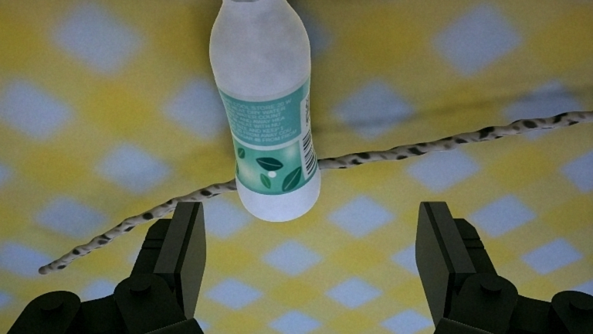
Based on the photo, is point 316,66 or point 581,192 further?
point 581,192

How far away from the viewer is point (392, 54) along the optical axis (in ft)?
0.87

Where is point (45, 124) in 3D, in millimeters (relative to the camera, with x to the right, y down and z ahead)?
(-116, -20, 290)

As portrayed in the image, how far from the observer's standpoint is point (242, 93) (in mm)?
230

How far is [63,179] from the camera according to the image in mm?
318

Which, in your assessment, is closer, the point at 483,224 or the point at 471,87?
the point at 471,87

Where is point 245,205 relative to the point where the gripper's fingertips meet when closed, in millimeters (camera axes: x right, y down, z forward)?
(-27, -1, 97)

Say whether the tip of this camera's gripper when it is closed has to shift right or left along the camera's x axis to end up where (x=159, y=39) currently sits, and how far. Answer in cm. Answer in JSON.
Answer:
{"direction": "left", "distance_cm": 6.1}

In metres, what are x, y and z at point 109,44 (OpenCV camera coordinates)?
(-0.077, -0.051, 0.259)

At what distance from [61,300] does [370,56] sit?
17.0 centimetres

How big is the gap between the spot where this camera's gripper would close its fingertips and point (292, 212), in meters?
0.09

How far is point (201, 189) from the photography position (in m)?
0.29

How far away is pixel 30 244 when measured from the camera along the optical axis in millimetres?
356

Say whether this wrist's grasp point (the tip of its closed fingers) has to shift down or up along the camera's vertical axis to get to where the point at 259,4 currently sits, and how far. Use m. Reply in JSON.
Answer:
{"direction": "up", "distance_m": 0.074}

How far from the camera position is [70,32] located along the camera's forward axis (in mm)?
254

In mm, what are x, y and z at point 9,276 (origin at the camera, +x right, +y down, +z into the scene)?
(-173, 66, 377)

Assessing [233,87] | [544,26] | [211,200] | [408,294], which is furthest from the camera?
[408,294]

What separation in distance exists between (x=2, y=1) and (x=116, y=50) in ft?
0.15

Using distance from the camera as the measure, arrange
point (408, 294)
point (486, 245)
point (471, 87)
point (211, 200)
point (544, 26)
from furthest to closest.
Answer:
point (408, 294)
point (486, 245)
point (211, 200)
point (471, 87)
point (544, 26)

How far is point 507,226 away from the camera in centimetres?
35.3

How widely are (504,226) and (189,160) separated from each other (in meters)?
0.18

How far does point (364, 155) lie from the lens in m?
0.28

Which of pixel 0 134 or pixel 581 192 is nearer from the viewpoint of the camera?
pixel 0 134

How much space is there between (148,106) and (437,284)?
0.17 m

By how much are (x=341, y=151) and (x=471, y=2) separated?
0.10 meters

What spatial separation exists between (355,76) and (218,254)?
5.87 inches

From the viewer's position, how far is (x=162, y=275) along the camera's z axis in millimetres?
151
